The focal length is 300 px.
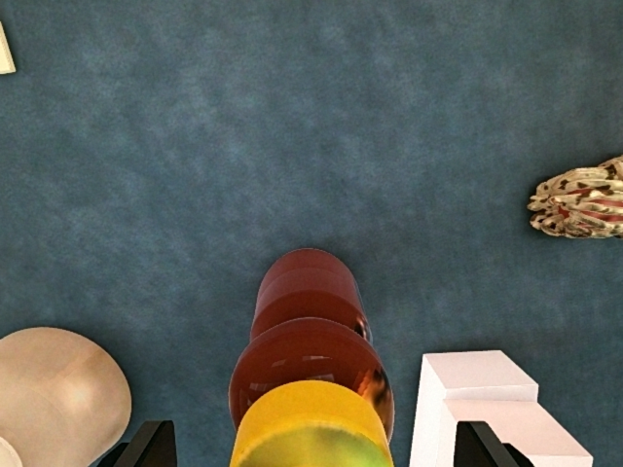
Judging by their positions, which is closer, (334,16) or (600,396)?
(334,16)

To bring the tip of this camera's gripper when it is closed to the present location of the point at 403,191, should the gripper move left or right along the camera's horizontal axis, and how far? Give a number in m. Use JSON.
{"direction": "right", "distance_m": 0.060}

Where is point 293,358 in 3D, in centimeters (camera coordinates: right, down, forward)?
(-0.5, 3.7, 9.0)

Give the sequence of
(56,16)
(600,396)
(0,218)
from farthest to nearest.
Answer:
(600,396) > (0,218) > (56,16)

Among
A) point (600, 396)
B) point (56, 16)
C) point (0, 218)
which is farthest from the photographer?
point (600, 396)

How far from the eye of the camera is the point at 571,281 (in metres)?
0.211

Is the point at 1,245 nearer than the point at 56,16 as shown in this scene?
No

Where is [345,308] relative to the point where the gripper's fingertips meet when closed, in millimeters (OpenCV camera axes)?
(13, -31, 31)

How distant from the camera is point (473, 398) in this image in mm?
184

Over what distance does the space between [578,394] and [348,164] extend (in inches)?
9.65

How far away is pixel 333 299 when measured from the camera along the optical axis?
130 mm

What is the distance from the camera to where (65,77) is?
18.6 centimetres

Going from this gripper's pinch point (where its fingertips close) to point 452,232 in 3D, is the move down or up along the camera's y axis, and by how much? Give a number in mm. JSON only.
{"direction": "up", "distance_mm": 64}

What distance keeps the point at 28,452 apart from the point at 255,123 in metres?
0.235

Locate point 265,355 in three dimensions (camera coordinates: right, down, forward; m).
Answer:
(-0.014, 0.038, 0.093)

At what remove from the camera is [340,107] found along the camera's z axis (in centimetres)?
19.0

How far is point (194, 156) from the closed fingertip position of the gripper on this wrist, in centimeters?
16.8

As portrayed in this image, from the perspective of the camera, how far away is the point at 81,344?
0.694ft

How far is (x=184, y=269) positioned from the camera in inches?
8.23

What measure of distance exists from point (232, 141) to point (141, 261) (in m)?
0.103

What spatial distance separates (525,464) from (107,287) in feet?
0.786

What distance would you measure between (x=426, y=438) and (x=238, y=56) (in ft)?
0.915

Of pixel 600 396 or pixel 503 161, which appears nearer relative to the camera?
pixel 503 161

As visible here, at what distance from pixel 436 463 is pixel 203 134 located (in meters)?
0.256

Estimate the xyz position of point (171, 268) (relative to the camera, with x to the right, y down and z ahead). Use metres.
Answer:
(-0.097, 0.024, 0.209)

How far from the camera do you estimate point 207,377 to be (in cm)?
22.4

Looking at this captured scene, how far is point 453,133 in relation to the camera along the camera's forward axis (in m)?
0.193
